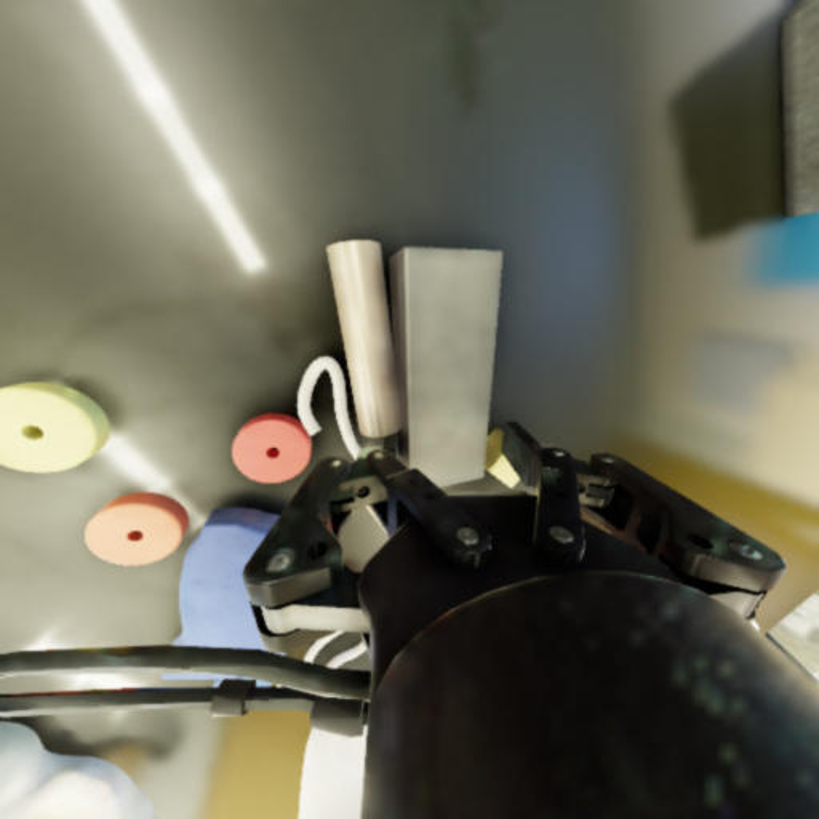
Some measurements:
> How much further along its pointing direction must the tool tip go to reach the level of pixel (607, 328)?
4.4 centimetres in the pointing direction.
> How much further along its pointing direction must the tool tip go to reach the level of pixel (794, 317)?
11.4 centimetres in the pointing direction.
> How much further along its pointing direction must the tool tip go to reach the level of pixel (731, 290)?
8.2 centimetres in the pointing direction.
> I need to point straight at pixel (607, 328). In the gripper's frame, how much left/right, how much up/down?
The in-plane displacement from the gripper axis to pixel (607, 328) amounts to 12.0 centimetres to the right and 6.1 centimetres up.
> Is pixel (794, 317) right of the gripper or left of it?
Pretty sure it's right.
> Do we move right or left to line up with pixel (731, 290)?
From what I can see, right.
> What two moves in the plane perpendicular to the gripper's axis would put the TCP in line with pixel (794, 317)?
You'd move 35.9 centimetres to the right and 6.6 centimetres up.
